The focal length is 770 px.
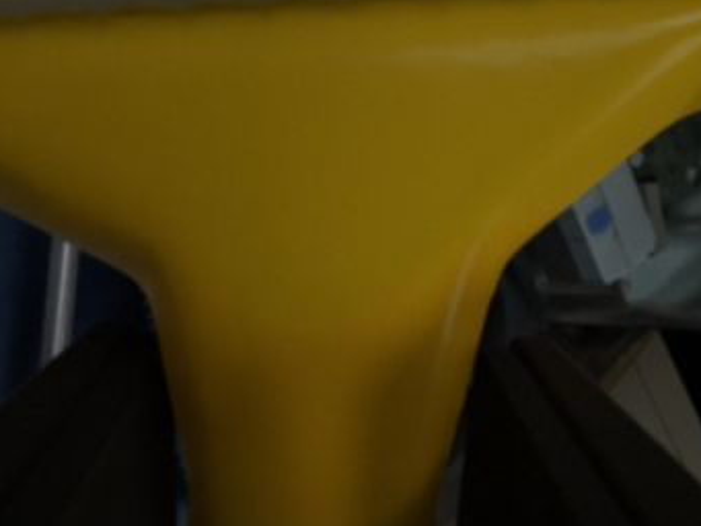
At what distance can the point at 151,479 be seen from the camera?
61mm

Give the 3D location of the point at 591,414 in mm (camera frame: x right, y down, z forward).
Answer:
(17, 11, 54)

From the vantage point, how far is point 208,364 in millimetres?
54

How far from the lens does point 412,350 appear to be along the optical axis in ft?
0.174

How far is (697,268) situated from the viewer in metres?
0.249

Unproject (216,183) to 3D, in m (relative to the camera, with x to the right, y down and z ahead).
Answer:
(-0.009, -0.005, 0.050)

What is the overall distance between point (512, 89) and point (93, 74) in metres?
0.026

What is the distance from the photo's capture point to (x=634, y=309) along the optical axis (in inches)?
9.59

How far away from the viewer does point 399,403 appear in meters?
0.054

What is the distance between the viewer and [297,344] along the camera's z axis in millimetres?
53

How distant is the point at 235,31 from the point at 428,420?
0.029m

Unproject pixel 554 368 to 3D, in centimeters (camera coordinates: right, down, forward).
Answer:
(1.6, 0.9, 6.3)

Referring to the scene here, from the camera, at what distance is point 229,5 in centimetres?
5.0

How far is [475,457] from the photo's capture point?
2.65 inches
